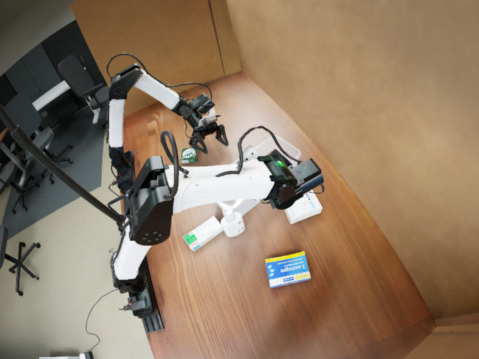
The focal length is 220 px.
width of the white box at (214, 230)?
The real-world width of the white box at (214, 230) is close to 2.2 inches.
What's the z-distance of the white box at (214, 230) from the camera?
The distance between the lens and the white box at (214, 230) is 25.9 inches.
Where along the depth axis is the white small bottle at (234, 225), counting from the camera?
From the viewpoint of this photo, the white small bottle at (234, 225) is 23.8 inches away.
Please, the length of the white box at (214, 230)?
At full length, the white box at (214, 230) measures close to 4.6 inches.
